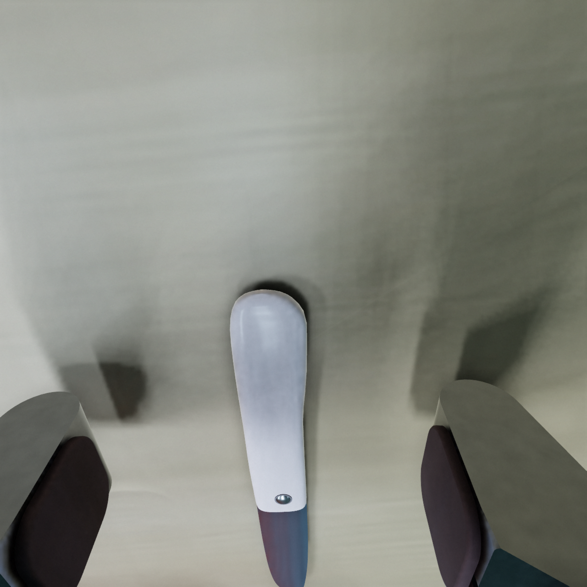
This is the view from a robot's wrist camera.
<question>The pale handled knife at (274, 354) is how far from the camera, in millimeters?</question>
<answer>~99 mm</answer>
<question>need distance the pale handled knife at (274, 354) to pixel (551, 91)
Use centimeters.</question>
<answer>~9.2 cm</answer>
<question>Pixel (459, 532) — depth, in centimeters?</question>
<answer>~7.4 cm</answer>
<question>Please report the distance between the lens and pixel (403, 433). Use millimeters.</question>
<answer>~132 mm</answer>
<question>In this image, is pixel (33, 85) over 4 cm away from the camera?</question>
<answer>Yes</answer>
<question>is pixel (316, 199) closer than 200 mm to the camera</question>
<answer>Yes</answer>
